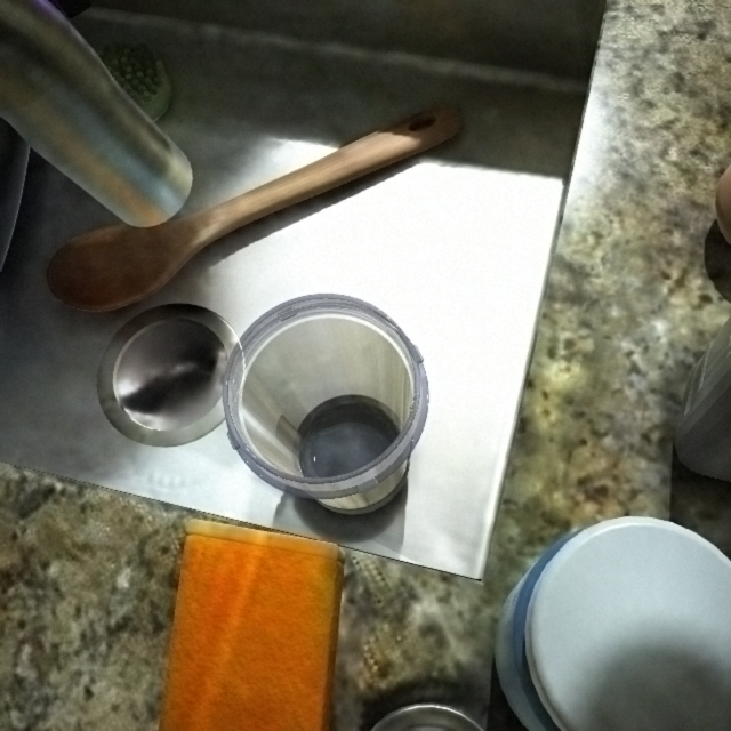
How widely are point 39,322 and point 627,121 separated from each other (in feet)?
1.382

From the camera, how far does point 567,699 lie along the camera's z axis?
26.2cm

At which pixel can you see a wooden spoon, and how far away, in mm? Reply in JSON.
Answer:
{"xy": [120, 271], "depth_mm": 625}

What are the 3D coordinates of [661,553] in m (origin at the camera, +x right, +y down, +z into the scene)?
(0.092, 0.058, 0.271)

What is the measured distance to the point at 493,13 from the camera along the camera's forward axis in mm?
606

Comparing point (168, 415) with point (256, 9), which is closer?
point (168, 415)

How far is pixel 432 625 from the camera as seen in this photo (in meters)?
0.387

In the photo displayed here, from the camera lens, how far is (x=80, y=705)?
389 millimetres

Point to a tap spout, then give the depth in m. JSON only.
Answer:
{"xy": [110, 167], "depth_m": 0.198}

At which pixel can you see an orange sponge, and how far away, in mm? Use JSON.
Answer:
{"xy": [267, 624], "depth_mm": 370}

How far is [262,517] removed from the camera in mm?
568

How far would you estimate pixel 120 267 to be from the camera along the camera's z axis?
2.053 feet

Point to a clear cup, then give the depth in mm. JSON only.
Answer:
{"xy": [321, 383], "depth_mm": 533}

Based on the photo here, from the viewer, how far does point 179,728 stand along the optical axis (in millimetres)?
360

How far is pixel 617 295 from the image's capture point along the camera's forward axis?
43.0 centimetres

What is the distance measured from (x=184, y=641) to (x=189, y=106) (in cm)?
44.8

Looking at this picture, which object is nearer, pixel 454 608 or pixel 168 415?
pixel 454 608

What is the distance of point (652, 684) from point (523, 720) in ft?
0.323

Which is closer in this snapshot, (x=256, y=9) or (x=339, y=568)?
(x=339, y=568)

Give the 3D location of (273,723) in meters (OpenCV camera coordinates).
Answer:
(-0.037, 0.146, 0.357)

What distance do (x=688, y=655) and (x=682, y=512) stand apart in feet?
0.461
